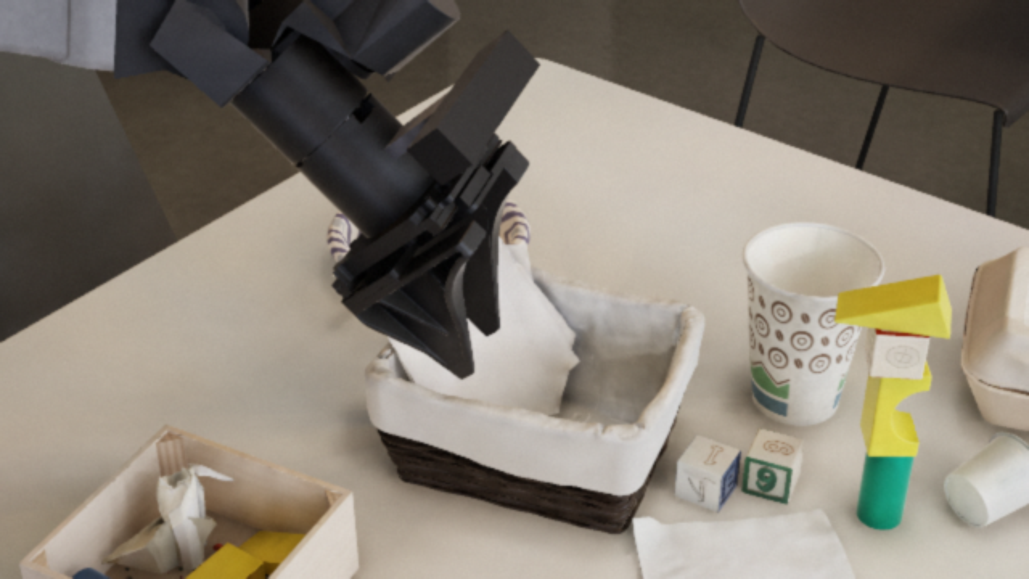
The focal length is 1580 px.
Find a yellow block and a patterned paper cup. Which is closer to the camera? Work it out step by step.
Yellow block: at (925, 304), depth: about 87.1 cm
Patterned paper cup: at (803, 317), depth: about 99.1 cm
Comparison: 87.1 < 99.1
Answer: yellow block
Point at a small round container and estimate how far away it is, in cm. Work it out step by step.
Location: (1002, 473)
Opposite edges: (972, 456), (1017, 508)
Apparent span = sqrt((1017 - 972)^2 + (508 - 456)^2) = 69 px
Real span: about 4.0 cm
Depth = focal length * real span / apparent span = 1580 * 4.0 / 69 = 91.6 cm
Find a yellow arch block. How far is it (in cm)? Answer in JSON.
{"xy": [878, 404], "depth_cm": 91.4}
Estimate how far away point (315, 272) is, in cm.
120.1
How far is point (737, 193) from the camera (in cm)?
129.6
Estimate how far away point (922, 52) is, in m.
2.13
